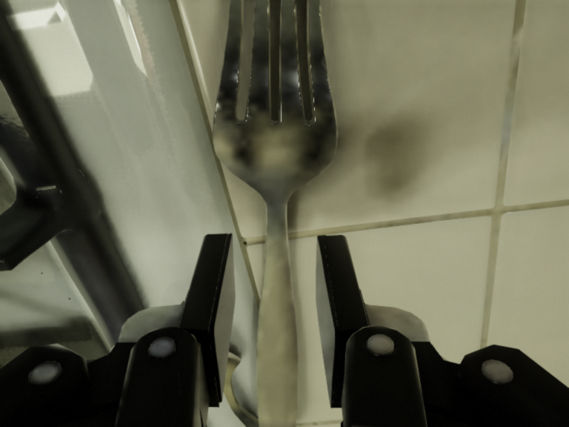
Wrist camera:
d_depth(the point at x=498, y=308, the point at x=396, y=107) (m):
0.048
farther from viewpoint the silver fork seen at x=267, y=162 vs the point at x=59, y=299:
point at x=59, y=299
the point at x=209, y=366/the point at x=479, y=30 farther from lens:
point at x=479, y=30
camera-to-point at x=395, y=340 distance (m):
0.092
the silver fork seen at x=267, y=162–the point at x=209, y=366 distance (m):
0.051
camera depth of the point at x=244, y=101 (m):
0.139
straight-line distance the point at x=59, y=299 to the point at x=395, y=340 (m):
0.192
